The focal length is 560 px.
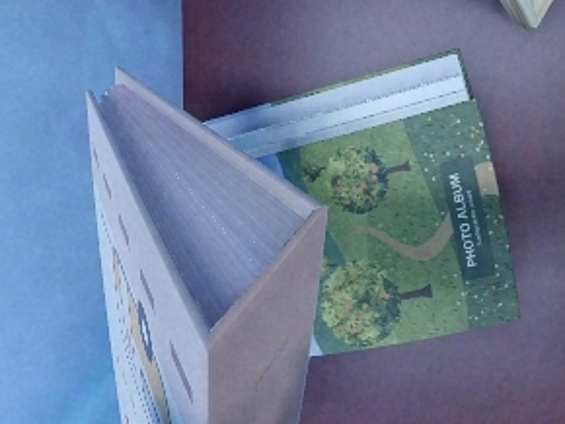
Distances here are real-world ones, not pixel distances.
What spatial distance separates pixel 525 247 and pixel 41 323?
285mm

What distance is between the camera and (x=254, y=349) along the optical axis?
0.09 metres

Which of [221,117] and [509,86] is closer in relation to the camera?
[509,86]

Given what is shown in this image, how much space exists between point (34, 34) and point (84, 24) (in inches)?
1.74

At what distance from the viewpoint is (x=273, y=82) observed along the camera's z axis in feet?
1.16

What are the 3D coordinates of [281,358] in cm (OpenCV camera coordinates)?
(0.0, 2.9, 10.7)

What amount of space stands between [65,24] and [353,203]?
0.627ft

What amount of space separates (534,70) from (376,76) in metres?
0.10

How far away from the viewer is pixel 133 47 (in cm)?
30.5

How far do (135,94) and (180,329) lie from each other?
0.398 feet

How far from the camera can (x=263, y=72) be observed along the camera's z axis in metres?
0.35

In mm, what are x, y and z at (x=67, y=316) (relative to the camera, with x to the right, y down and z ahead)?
(-103, 53, 257)

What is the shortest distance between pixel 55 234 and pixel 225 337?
19.5 centimetres

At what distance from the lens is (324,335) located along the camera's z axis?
0.35 metres

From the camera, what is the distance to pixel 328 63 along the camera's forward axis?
34.0cm

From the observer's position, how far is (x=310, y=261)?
0.11 m

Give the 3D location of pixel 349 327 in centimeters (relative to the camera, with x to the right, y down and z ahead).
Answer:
(4.2, 7.2, 34.3)

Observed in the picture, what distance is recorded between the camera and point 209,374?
76mm

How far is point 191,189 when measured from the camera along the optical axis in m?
0.12
